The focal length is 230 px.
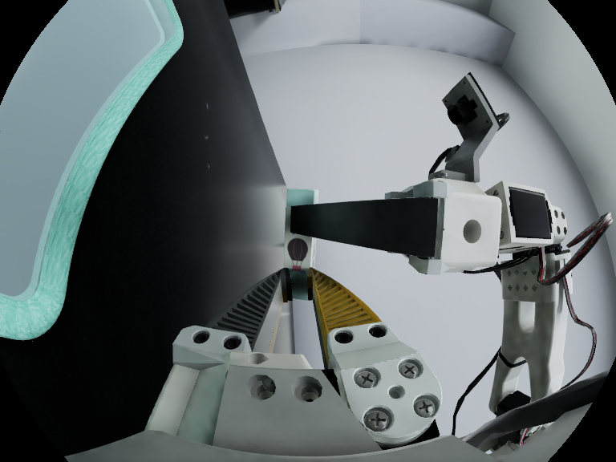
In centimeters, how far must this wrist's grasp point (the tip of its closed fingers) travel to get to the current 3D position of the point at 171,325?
10.7

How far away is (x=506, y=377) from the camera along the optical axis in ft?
0.322

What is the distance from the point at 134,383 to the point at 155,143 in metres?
0.147

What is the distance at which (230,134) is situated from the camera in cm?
25.9

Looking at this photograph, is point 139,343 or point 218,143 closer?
point 139,343

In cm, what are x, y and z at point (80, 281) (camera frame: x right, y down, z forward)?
(-9.9, 2.2, 6.3)

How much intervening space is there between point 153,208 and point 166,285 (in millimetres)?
51

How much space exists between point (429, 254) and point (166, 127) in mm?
179

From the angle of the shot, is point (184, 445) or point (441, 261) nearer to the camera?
point (184, 445)

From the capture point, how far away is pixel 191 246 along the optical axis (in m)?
0.165

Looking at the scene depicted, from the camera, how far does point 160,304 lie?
4.65 inches

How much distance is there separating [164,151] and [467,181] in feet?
0.619

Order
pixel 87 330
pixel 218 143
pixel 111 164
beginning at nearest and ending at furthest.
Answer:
pixel 87 330
pixel 111 164
pixel 218 143

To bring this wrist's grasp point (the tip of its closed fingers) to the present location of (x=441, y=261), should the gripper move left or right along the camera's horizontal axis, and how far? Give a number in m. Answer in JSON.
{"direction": "right", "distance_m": 0.045}

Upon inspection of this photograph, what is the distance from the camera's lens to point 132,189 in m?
0.103

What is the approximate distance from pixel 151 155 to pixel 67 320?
109 millimetres

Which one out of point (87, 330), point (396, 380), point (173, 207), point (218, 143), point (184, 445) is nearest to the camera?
point (184, 445)

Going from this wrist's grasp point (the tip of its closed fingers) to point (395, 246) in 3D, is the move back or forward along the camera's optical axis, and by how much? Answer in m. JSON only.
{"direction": "back", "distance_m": 0.035}

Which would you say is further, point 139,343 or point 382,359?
point 139,343

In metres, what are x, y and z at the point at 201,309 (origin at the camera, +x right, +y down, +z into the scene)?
(-0.088, 0.065, 0.168)

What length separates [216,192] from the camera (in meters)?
0.217

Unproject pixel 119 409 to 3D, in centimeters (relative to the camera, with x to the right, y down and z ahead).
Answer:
(-9.3, 8.9, 6.1)

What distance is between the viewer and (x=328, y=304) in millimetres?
83

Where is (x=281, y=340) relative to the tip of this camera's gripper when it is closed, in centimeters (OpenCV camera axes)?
(-6.2, 20.2, 31.0)

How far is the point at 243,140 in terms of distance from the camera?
1.013ft

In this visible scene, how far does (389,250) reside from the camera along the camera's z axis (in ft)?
0.286

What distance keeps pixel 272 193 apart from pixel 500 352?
46.8 centimetres
